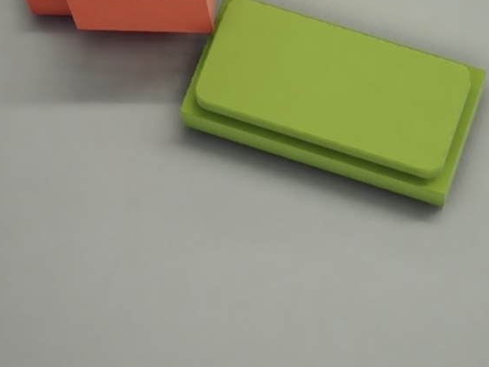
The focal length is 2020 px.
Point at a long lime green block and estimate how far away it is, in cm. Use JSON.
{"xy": [247, 94], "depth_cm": 45.1}
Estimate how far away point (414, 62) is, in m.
0.45
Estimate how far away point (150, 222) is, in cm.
45.6
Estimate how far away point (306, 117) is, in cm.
44.8
